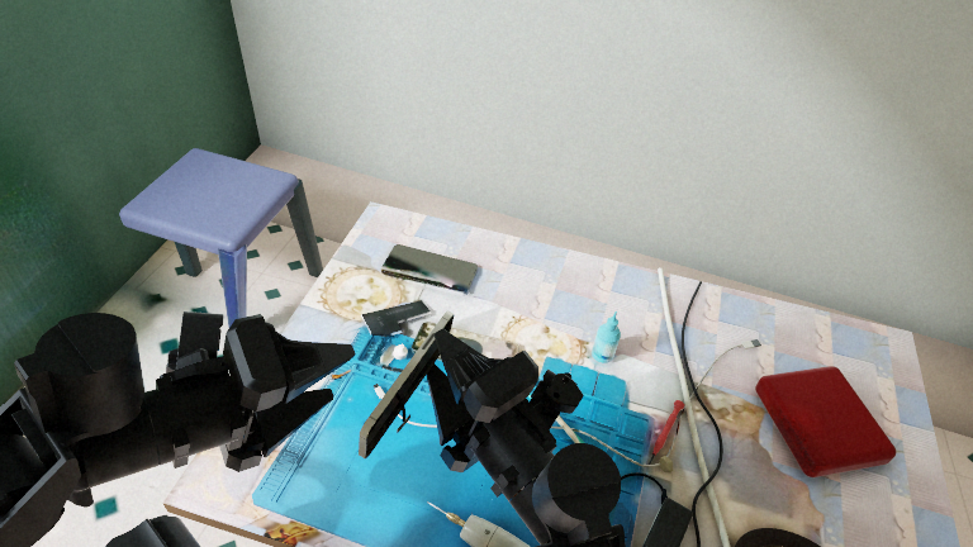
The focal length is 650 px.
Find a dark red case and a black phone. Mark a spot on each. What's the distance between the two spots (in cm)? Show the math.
Dark red case: pixel (800, 399), depth ≈ 90.3 cm
Black phone: pixel (450, 280), depth ≈ 105.9 cm
Offset across the image ≈ 51.9 cm
Depth offset = 105.9 - 90.3 = 15.6 cm
Total distance = √(offset across the image² + depth offset²) = √(51.9² + 15.6²) = 54.2 cm
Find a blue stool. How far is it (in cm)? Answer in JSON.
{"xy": [207, 195], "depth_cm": 170.2}
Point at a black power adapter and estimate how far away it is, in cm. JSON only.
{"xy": [678, 521], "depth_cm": 76.6}
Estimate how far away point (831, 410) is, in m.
0.893
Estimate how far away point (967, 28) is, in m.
1.563
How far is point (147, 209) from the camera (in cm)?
165.0
